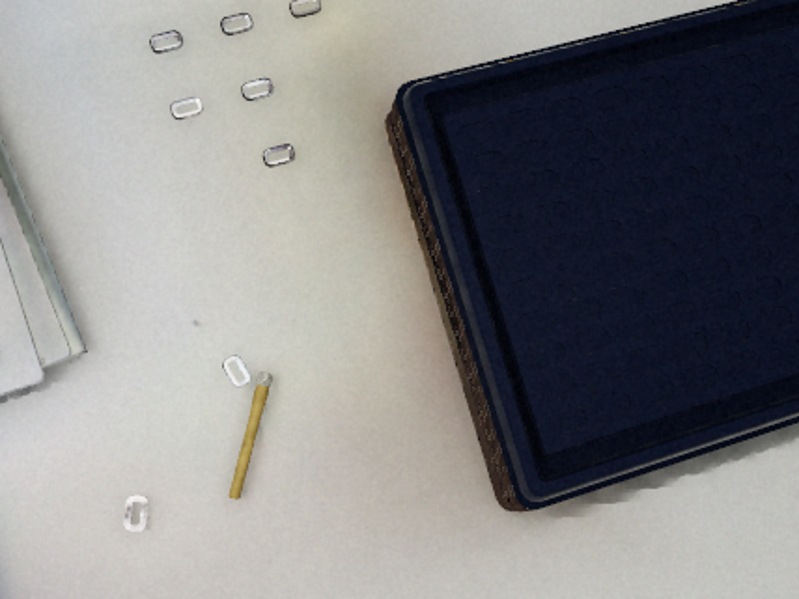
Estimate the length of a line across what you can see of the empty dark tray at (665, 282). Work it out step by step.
Actual span ≈ 20.3 cm
Edges: (632, 26), (768, 432)
Span in pixels = √((768 - 632)² + (432 - 26)²) = 428 px
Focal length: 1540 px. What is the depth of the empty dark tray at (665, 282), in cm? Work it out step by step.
Depth = focal length · actual span / span in pixels = 1540 · 20.3 / 428 = 73.0 cm
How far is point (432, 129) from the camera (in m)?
0.706
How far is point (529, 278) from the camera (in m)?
0.705
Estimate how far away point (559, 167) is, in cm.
71.9
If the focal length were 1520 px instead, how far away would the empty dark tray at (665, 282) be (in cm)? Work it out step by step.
Depth = focal length · actual span / span in pixels = 1520 · 20.3 / 428 = 72.1 cm
